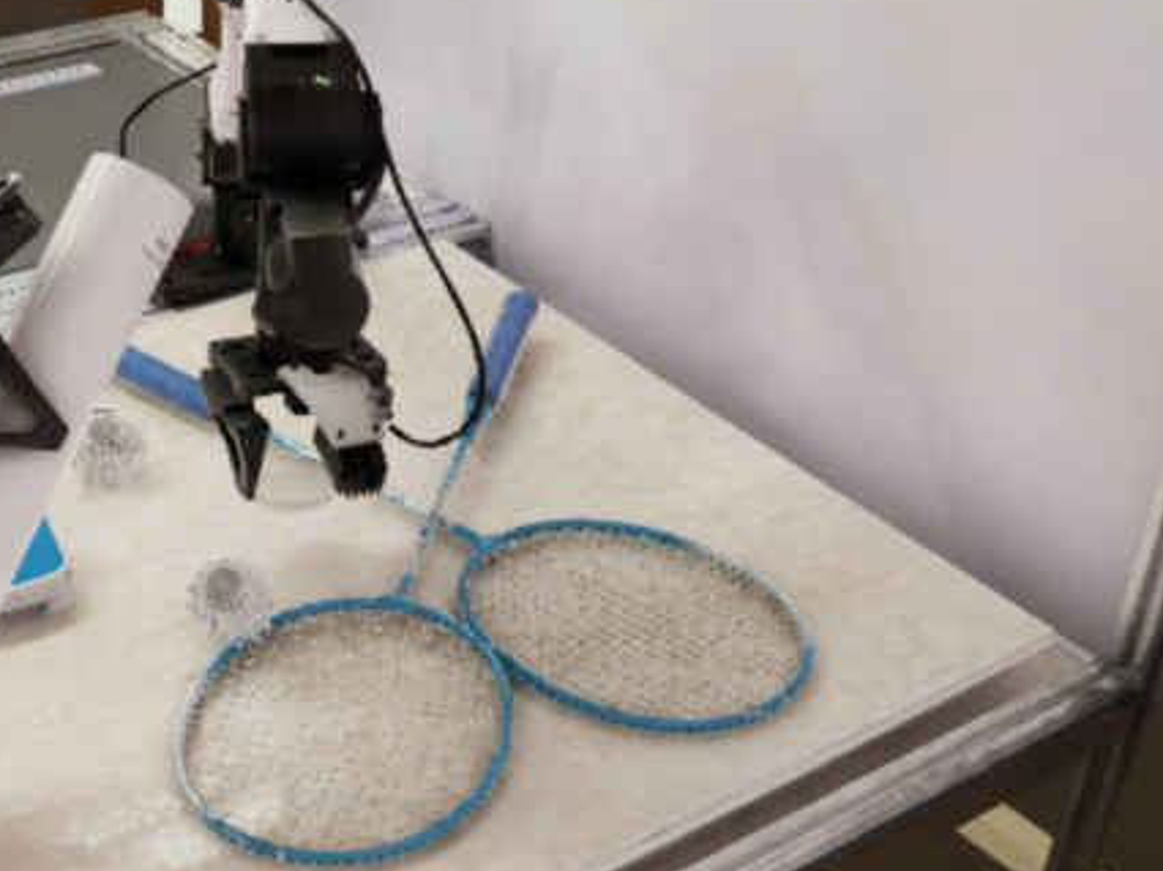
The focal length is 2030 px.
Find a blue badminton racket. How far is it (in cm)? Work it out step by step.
Position in the image: (806, 645)
Edge pixels: (456, 590), (813, 662)
Size in the image = sqrt((813 - 456)**2 + (662 - 590)**2) = 364 px
Real size ~ 23.9 cm
Distance from the camera = focal length * real size / size in the image = 2030 * 23.9 / 364 = 133.3 cm
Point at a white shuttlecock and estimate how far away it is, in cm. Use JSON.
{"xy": [102, 432], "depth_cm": 149.1}
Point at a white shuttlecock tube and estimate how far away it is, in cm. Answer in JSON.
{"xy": [64, 359], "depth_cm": 113.7}
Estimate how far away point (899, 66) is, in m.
1.39
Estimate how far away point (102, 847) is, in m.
1.16
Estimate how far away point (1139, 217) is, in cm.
127.8
